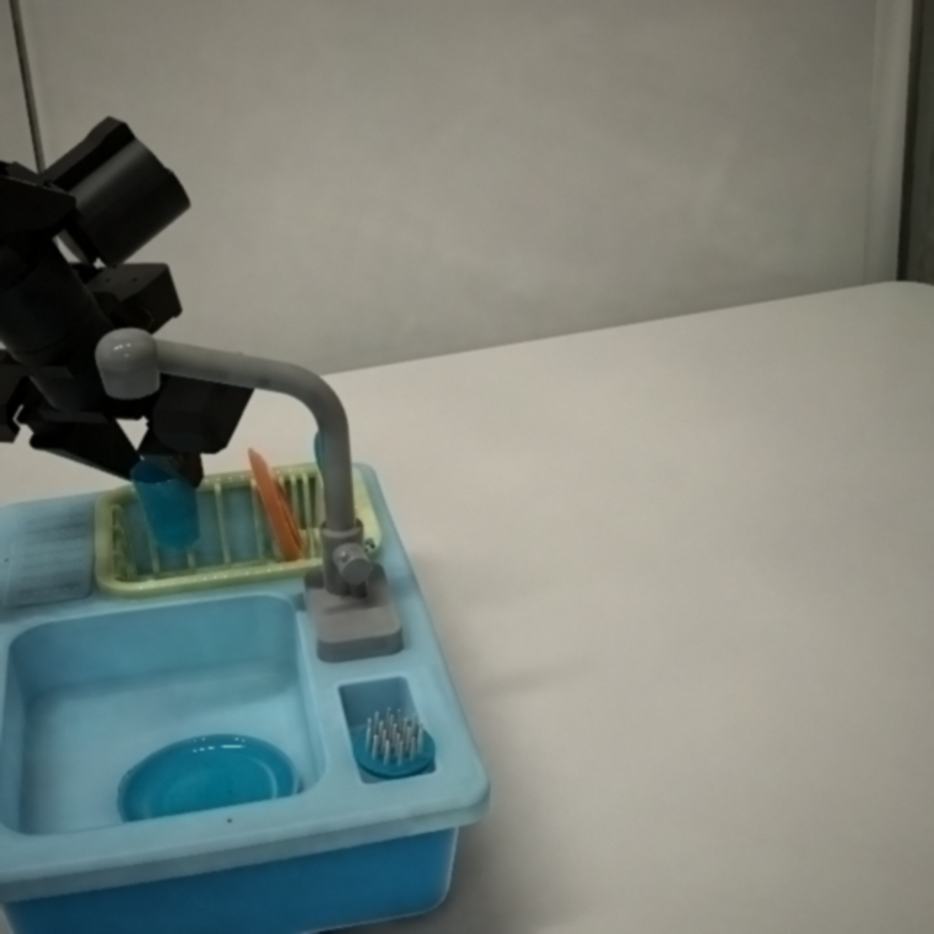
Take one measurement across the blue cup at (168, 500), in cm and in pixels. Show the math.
Actual size ≈ 3.6 cm
Endpoints: (143, 510), (196, 490)
Size in the image = √((196 − 143)² + (510 − 490)²) = 57 px
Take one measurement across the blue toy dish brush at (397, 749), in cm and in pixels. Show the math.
Actual size ≈ 3.9 cm
Endpoints: (367, 720), (421, 773)
Size in the image = √((421 − 367)² + (773 − 720)²) = 76 px
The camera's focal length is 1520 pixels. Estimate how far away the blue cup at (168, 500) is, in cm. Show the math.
Depth = focal length × actual size / size in the image = 1520 × 3.6 / 57 = 96.0 cm
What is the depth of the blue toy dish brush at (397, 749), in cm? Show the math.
Depth = focal length × actual size / size in the image = 1520 × 3.9 / 76 = 78.0 cm
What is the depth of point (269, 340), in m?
1.449
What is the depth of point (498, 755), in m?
0.947
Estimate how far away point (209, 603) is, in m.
0.935
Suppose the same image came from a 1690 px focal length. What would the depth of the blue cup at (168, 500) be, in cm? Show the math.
Depth = focal length × actual size / size in the image = 1690 × 3.6 / 57 = 106.7 cm
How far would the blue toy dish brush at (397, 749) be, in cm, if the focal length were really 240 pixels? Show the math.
Depth = focal length × actual size / size in the image = 240 × 3.9 / 76 = 12.3 cm
